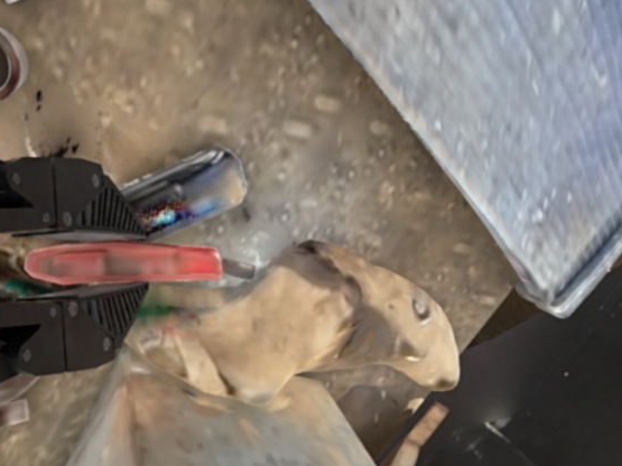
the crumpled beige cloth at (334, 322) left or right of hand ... right
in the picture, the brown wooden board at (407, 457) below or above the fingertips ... below
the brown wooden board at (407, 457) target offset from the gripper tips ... 0.188 m to the right; 0.179 m down; 0.169 m forward
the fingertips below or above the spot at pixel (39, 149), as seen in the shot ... below
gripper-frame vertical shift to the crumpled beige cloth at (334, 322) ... 0.054 m down
